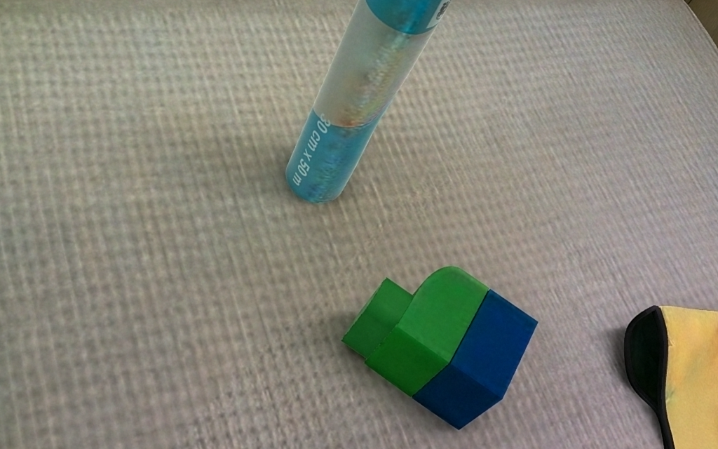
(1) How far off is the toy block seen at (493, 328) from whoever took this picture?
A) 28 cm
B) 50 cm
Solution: B
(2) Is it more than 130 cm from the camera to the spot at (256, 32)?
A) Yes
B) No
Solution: B
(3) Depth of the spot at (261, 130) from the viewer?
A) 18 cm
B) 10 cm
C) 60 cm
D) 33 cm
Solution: C
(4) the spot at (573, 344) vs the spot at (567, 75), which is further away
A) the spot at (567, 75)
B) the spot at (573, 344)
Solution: A
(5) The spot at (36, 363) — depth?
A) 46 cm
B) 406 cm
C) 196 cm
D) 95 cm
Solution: A
